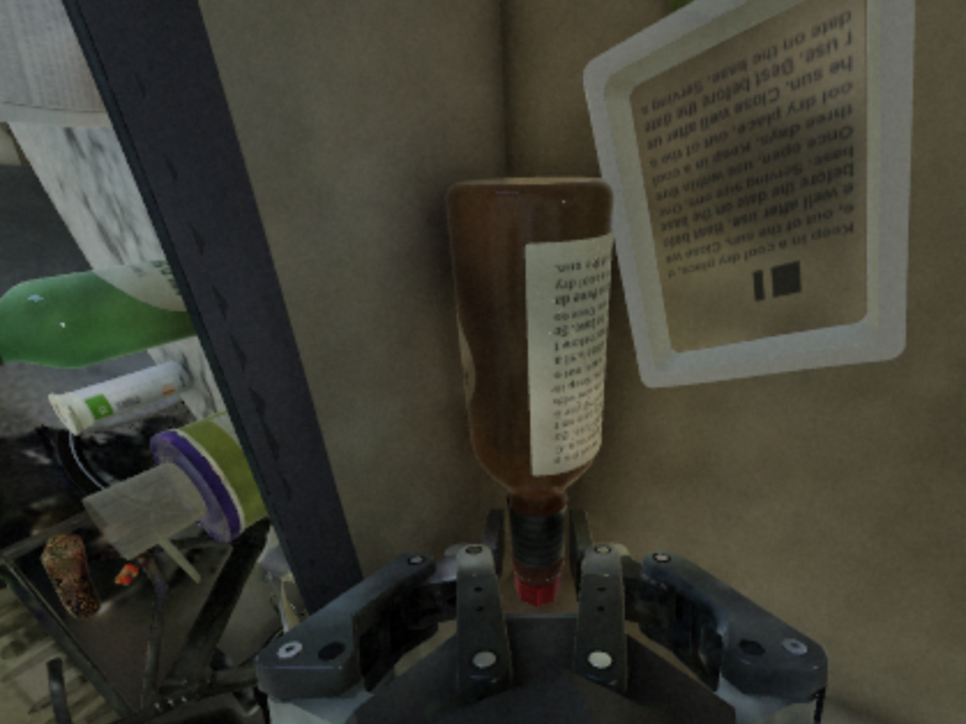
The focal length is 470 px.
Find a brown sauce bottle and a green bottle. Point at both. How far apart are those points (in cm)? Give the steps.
Brown sauce bottle: pixel (547, 370), depth ≈ 14.6 cm
Green bottle: pixel (44, 326), depth ≈ 23.9 cm
Offset in the image plane ≈ 25.4 cm
Depth offset = 23.9 − 14.6 = 9.3 cm
Straight-line distance = √(offset in the image plane² + depth offset²) = √(25.4² + 9.3²) = 27.0 cm
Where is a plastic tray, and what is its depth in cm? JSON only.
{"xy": [729, 118], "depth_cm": 12.9}
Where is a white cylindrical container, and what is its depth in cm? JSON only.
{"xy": [157, 383], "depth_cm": 40.0}
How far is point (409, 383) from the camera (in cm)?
16.2
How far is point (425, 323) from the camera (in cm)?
16.0
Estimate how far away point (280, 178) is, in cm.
10.8
